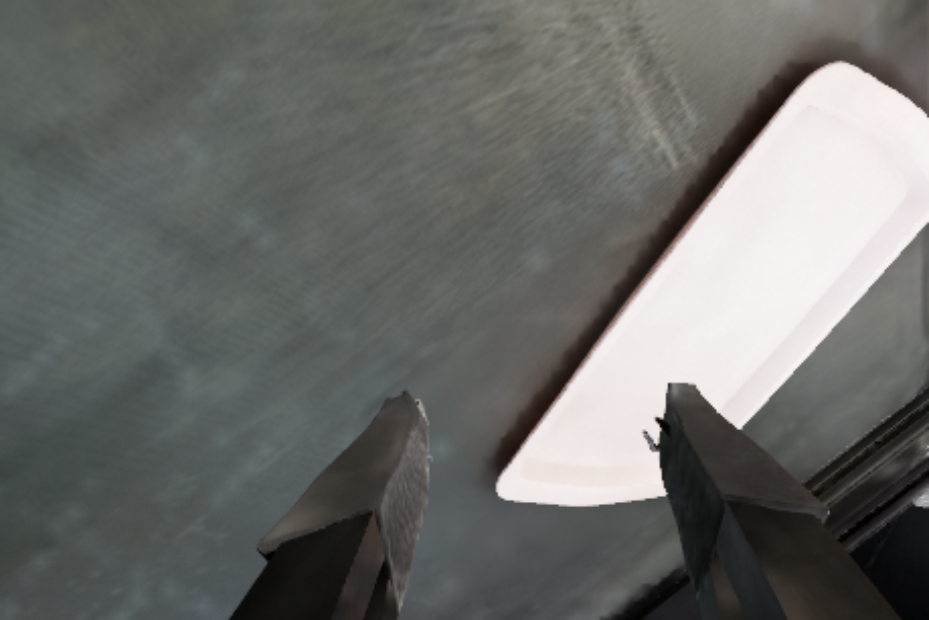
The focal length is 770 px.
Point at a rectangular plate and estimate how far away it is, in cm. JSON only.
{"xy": [859, 209], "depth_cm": 34.0}
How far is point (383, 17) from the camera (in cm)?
17.9
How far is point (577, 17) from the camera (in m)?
0.205
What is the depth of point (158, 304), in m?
0.200
